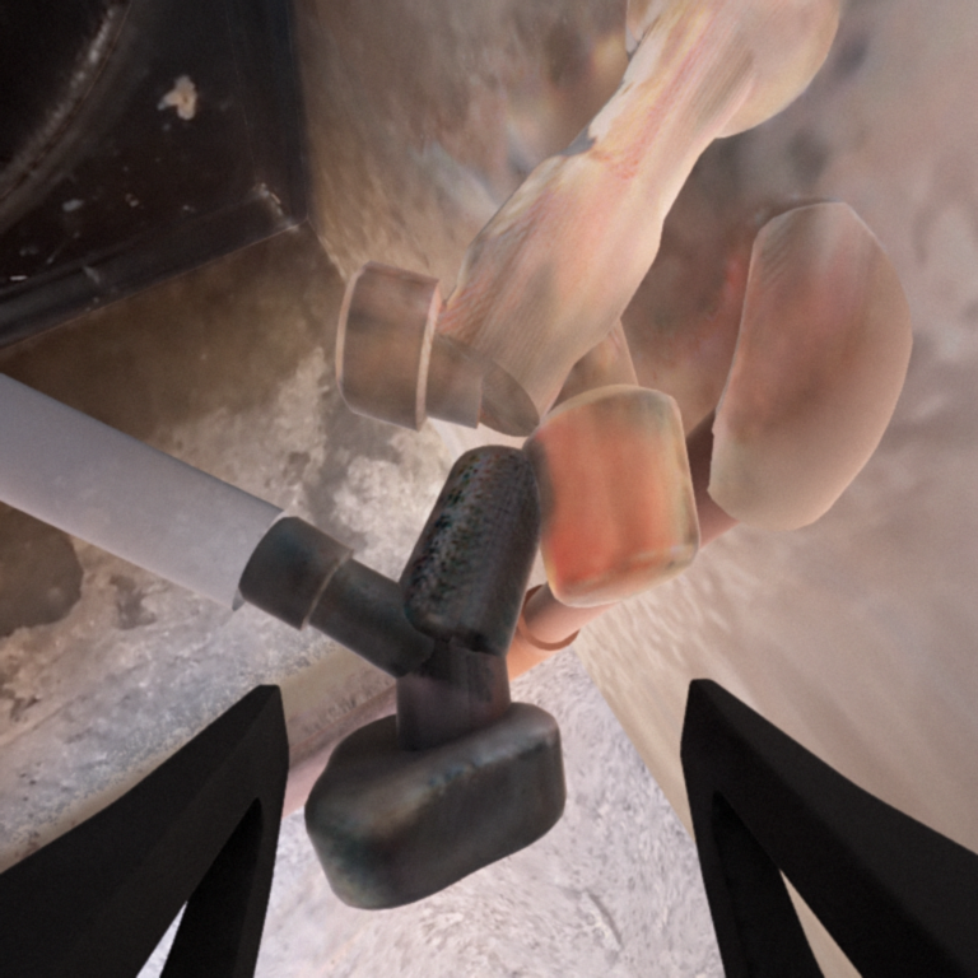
How far off is pixel 334,404 from whoever took this picture? A rough figure will do. Say it as you would aloud.
forty-five centimetres
How much approach distance remains between the fingertips and pixel 145,108? A rough figure will do. Say it as you would aloud.
thirty-three centimetres
Which way, up or down in its own camera frame, should the end effector shift to point directly at pixel 145,108?
up
Are my finger tips less than 20 centimetres off from pixel 338,736? Write 1 for yes and 0 for no.
0
What's the lateral misalignment of pixel 145,108 relative to the jaws? A rough figure will do. Say it as you would aloud.
fifteen centimetres to the left
In the left-right direction, how far is pixel 334,404 from the fingers? A rough figure will do. Say it as you would aloud.
eight centimetres to the left
